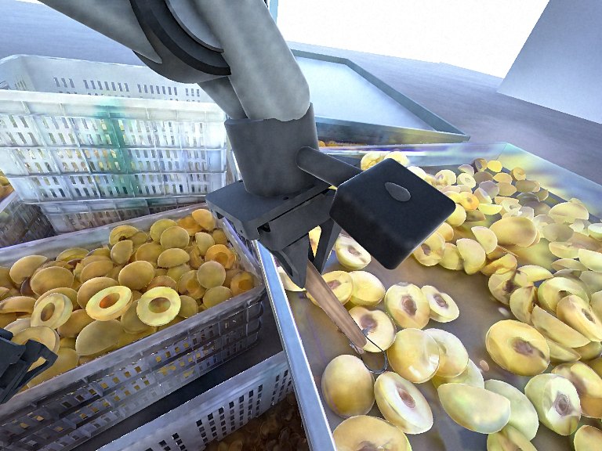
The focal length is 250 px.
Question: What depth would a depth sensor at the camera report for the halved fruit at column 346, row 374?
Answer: 0.300 m

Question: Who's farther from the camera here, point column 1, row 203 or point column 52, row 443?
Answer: point column 1, row 203

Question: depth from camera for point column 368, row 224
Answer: 0.108 m

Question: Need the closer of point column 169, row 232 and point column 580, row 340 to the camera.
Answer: point column 580, row 340

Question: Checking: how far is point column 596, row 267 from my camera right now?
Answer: 0.483 m

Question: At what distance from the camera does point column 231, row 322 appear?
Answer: 0.579 m

